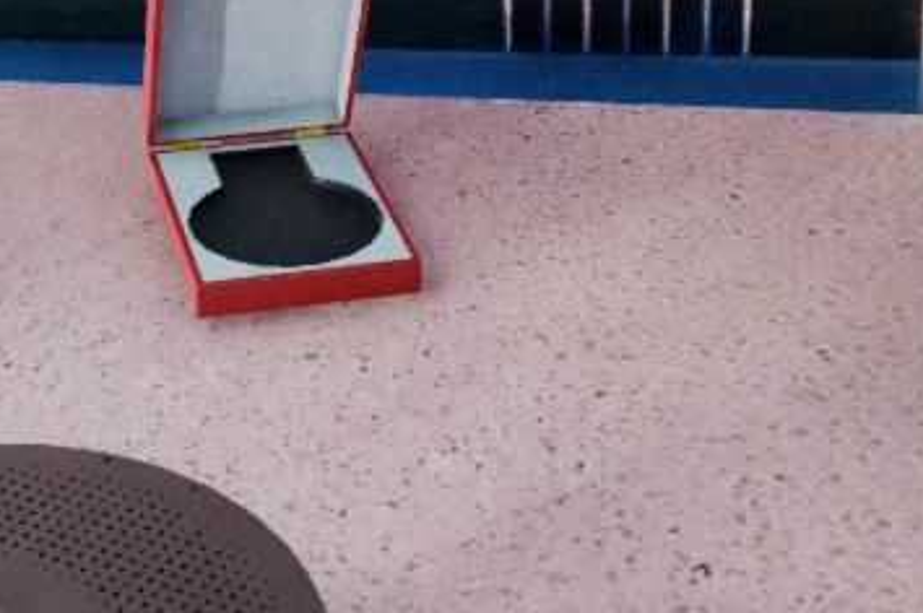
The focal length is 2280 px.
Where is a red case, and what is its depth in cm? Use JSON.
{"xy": [214, 11], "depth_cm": 90.8}
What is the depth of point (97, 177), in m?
0.96
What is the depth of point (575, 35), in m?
1.07
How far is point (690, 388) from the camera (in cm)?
79.9
